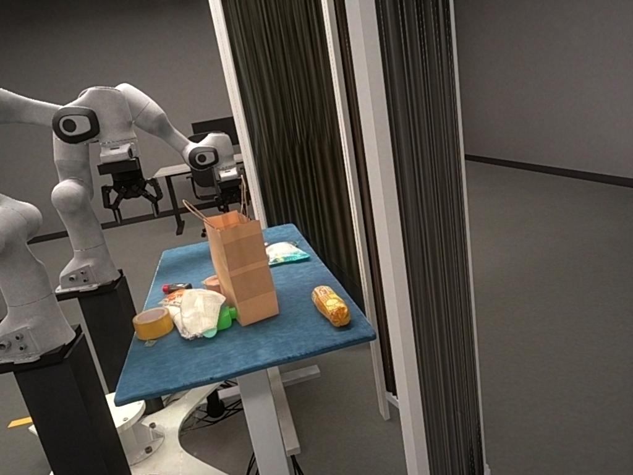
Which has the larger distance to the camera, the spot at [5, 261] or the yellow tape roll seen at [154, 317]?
The yellow tape roll seen at [154, 317]
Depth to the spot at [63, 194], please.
Approx. 1.54m
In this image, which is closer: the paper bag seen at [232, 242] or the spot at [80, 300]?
The paper bag seen at [232, 242]
